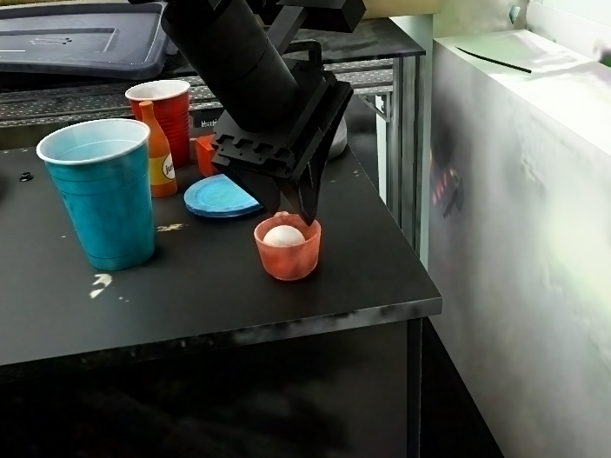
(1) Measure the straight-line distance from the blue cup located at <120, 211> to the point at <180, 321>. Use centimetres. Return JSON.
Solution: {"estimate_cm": 11.7}
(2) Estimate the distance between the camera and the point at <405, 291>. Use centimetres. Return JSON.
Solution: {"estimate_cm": 54.8}
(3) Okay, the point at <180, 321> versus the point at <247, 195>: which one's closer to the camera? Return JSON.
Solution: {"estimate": "point at <180, 321>"}
